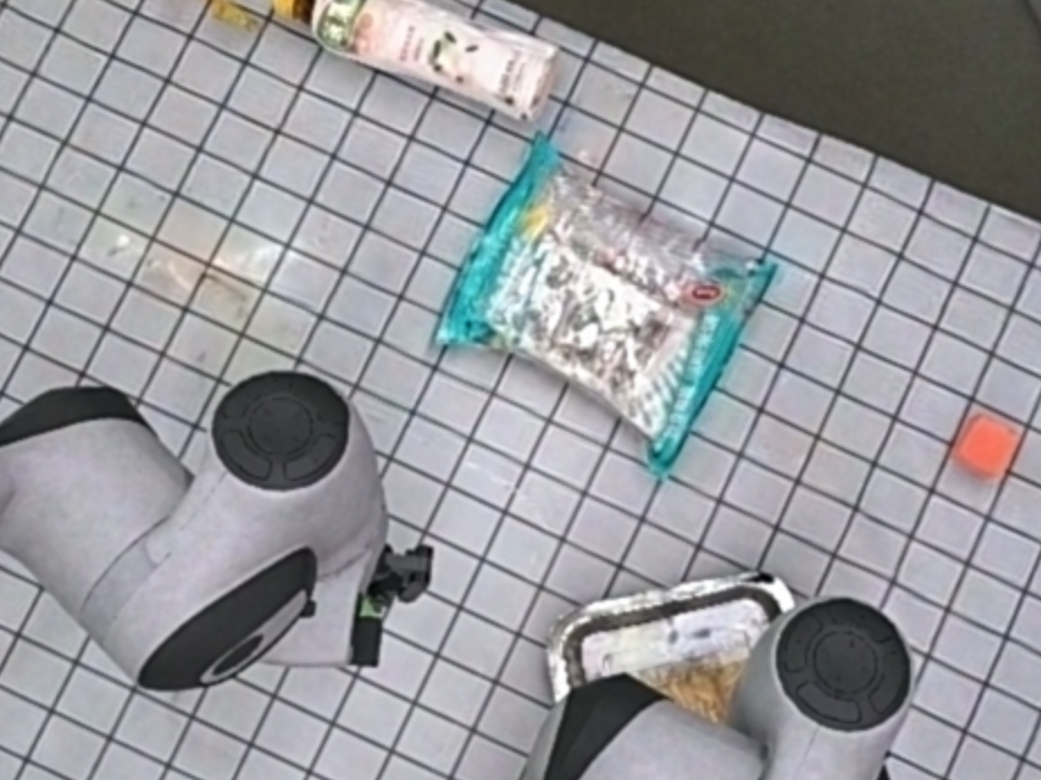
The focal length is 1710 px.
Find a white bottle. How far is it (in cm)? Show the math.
Position in the image: (401, 32)
Edges: (410, 76), (436, 5)
Span in pixels = √((436 − 410)² + (76 − 5)²) = 76 px
True span ≈ 5.6 cm
Depth = focal length × true span / span in pixels = 1710 × 5.6 / 76 = 126.0 cm
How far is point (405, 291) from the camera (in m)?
1.301
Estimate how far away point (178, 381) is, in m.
1.285
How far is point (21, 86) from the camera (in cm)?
131.4
